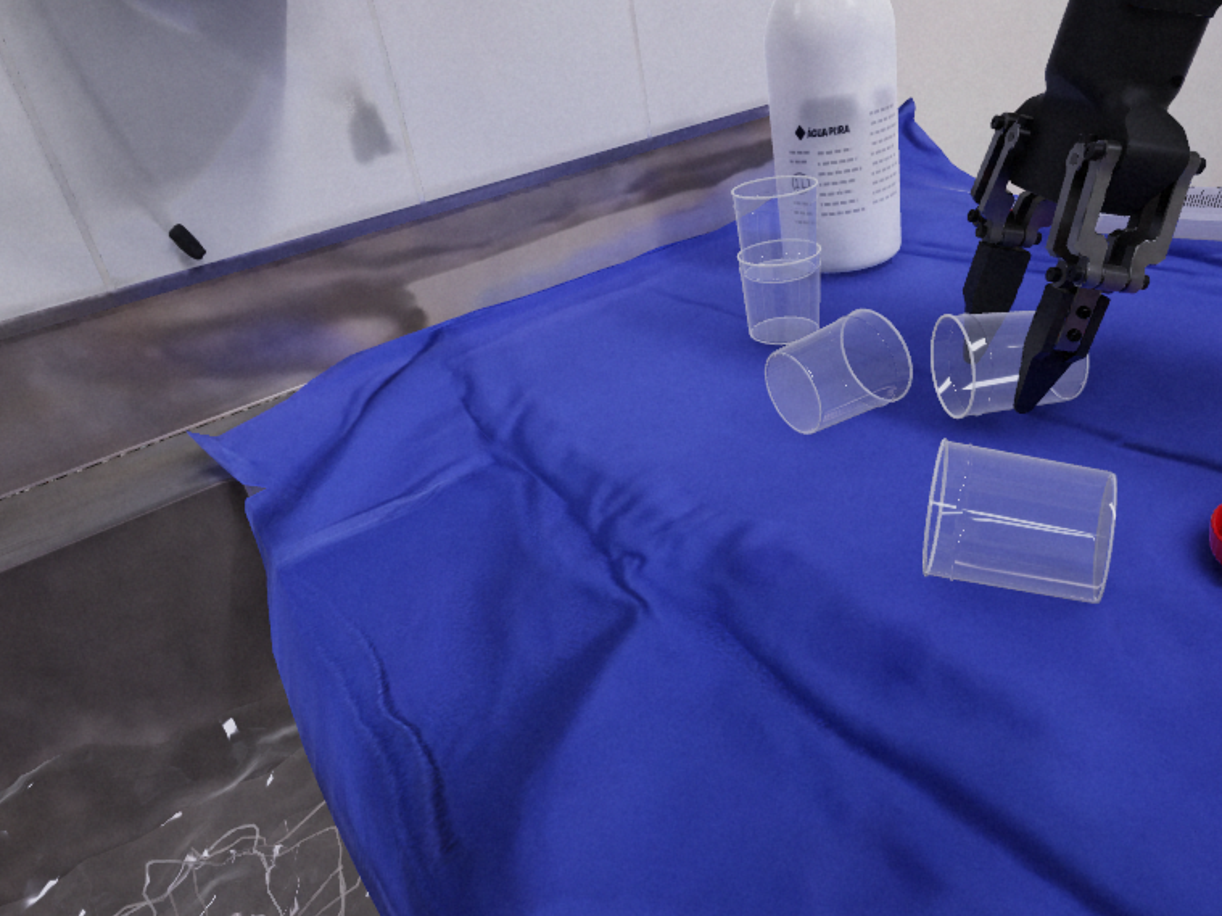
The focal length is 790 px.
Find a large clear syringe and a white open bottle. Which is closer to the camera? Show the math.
Large clear syringe: at (1211, 221), depth ≈ 46.3 cm
White open bottle: at (842, 92), depth ≈ 51.6 cm
Depths: 46.3 < 51.6
Answer: large clear syringe
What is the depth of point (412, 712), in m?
0.272
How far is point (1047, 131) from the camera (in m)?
0.339
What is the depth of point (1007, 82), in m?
0.909
